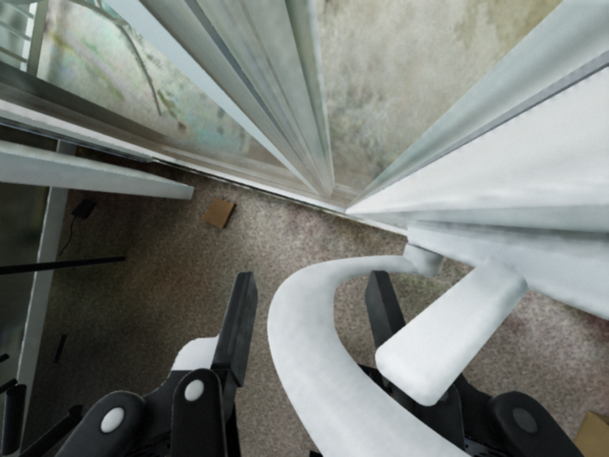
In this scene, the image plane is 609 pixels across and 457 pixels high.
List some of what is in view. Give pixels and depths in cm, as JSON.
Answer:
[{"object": "brown block", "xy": [223, 216], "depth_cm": 111.3}]

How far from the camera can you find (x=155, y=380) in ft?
4.155

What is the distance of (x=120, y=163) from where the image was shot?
121.6cm

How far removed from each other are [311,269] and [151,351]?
5.128 feet

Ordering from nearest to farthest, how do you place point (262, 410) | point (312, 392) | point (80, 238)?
1. point (312, 392)
2. point (262, 410)
3. point (80, 238)

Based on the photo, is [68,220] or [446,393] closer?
[446,393]

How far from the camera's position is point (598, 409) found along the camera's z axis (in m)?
0.962

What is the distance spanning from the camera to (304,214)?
1.091 m

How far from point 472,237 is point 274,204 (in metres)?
1.057

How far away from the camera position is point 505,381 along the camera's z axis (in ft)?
3.306

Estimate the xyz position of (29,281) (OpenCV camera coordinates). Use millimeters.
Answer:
(-1465, 281, 1232)

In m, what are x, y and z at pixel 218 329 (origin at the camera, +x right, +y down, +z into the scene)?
(-0.444, 0.522, 1.193)

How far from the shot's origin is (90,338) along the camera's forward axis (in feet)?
4.307

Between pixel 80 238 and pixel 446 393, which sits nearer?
pixel 446 393

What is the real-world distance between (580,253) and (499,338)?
133.1 centimetres

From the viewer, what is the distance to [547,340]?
0.974 meters

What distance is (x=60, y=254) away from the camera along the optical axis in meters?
1.301

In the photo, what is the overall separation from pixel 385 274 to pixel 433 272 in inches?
2.48
